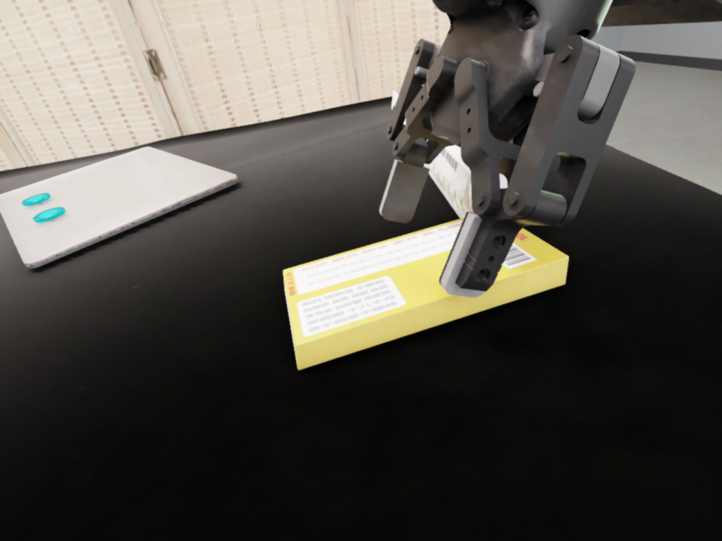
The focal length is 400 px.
The distance from the camera to the spot at pixel column 454, row 456 is 147 millimetres.
Taking the spot at pixel column 570, row 39 as the reference, the spot at pixel column 656, row 181 is farther away by 174 millimetres.
Along the optical axis, the silver laptop located at column 96, row 217 is offset behind the spot at pixel column 538, row 268 by 202 millimetres.
Measured from the camera, the spot at pixel column 638, row 418 is 148 millimetres away.
The camera sees the spot at pixel column 189, row 97 at a depth of 710 millimetres.
Measured from the camera, the spot at pixel column 259, row 25 is 784 millimetres away.
The distance of the spot at pixel column 454, row 456 from the silver laptop located at column 96, row 217 is about 418 millimetres.
